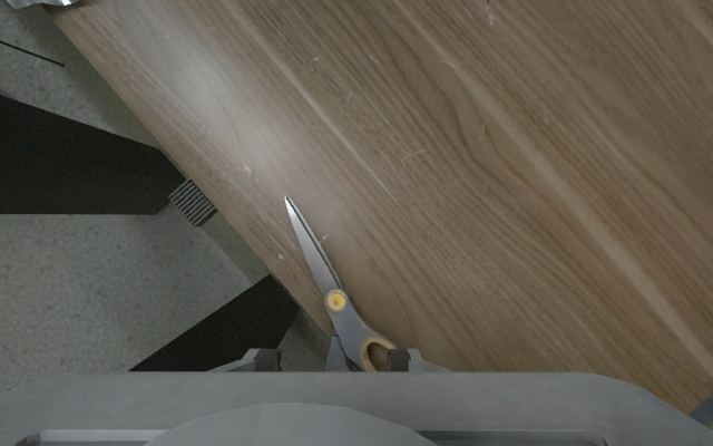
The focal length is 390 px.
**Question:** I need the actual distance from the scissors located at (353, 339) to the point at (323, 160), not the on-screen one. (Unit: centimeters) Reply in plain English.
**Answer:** From the scissors located at (353, 339) to the point at (323, 160) it is 14.6 cm.

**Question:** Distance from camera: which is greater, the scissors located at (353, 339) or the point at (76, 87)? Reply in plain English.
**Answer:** Of the scissors located at (353, 339) and the point at (76, 87), the one sitting further away is the point at (76, 87).

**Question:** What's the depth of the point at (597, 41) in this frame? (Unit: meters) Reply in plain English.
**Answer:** The distance between the lens and the point at (597, 41) is 0.321 m.

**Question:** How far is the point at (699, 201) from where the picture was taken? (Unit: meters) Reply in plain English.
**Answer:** The distance from the camera to the point at (699, 201) is 0.324 m.

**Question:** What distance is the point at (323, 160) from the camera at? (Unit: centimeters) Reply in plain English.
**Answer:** The point at (323, 160) sits 32.2 cm from the camera.

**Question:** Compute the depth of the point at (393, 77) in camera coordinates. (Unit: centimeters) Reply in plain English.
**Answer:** The depth of the point at (393, 77) is 32.1 cm.

